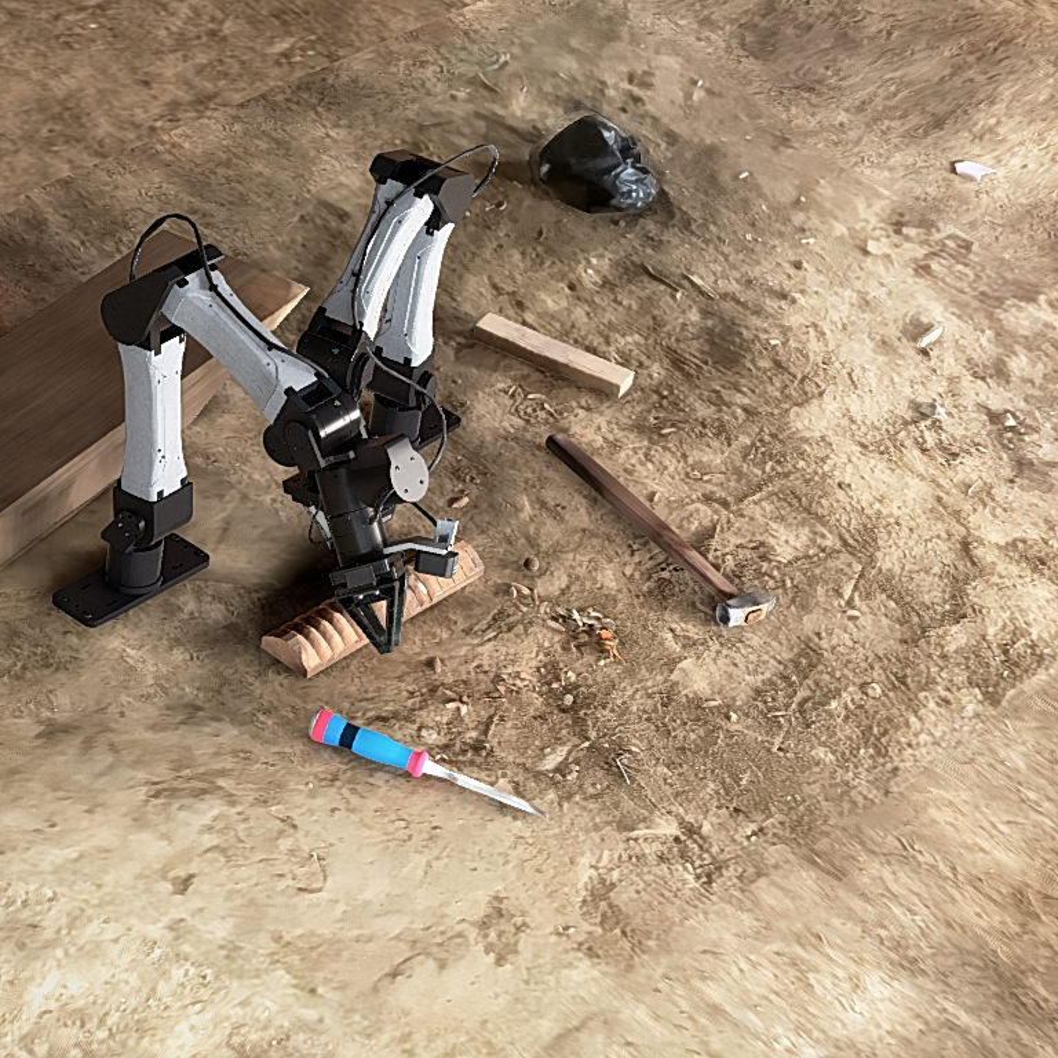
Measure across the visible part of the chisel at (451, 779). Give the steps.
Real span ≈ 27.3 cm
Edges: (311, 721), (540, 816)
Apparent span = √((540 - 311)² + (816 - 721)²) = 248 px
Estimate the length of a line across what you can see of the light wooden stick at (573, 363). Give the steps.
Real span ≈ 22.0 cm
Edges: (476, 323), (629, 386)
Apparent span = √((629 - 476)² + (386 - 323)²) = 165 px
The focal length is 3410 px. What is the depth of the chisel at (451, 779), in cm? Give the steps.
Depth = focal length · real span / apparent span = 3410 · 27.3 / 248 = 375.4 cm
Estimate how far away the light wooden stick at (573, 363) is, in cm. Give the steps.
Depth = focal length · real span / apparent span = 3410 · 22.0 / 165 = 454.7 cm
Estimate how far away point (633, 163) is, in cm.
485.7
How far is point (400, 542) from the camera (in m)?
3.671
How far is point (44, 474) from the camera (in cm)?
396.6
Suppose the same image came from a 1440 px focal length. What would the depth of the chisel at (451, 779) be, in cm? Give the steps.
Depth = focal length · real span / apparent span = 1440 · 27.3 / 248 = 158.5 cm
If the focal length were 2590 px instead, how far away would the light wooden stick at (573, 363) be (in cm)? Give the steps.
Depth = focal length · real span / apparent span = 2590 · 22.0 / 165 = 345.3 cm
